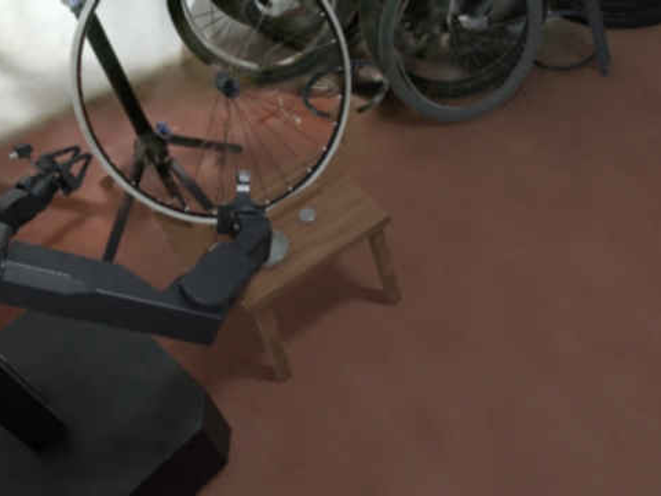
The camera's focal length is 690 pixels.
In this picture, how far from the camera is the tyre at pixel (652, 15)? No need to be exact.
2.4 metres
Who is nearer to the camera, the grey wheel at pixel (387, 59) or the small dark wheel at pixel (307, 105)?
the grey wheel
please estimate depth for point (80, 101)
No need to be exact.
1.5 metres
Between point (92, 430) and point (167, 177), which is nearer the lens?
point (92, 430)
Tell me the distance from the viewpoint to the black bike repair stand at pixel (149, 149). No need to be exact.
1.9 metres
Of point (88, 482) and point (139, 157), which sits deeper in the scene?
point (139, 157)
